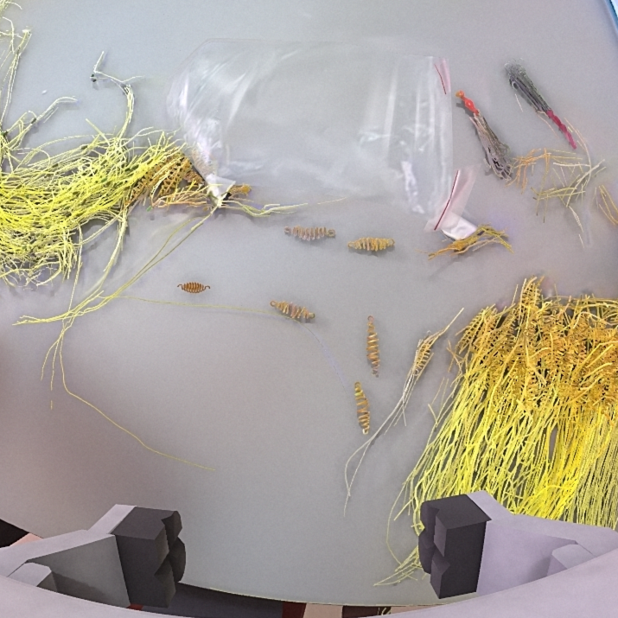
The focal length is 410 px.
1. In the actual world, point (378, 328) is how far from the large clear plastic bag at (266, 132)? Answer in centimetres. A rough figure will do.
About 15 cm
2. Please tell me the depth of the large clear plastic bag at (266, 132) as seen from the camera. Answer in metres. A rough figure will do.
About 0.25 m
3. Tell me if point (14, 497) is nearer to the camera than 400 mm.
Yes
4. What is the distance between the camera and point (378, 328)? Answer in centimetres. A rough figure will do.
About 26 cm
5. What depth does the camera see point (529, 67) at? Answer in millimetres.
About 283 mm
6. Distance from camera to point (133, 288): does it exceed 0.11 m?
Yes
